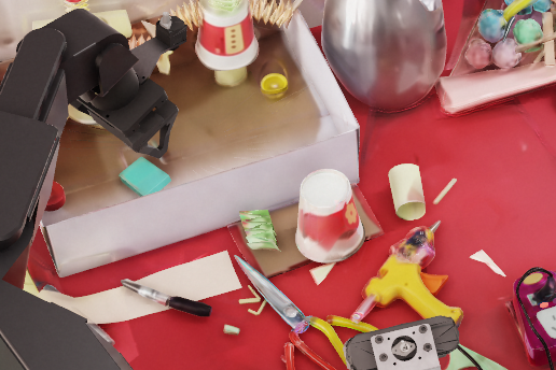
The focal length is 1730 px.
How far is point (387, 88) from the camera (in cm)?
200.5
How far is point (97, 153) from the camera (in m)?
2.01
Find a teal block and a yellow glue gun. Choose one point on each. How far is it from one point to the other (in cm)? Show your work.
Teal block: pixel (136, 178), depth ≈ 197.4 cm
Yellow glue gun: pixel (419, 247), depth ≈ 187.4 cm
Gap in the image plane ≈ 32.8 cm
Depth gap = 197.4 − 187.4 = 10.0 cm
Total distance = √(gap in the image plane² + depth gap²) = √(32.8² + 10.0²) = 34.3 cm
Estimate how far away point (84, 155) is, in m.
2.01
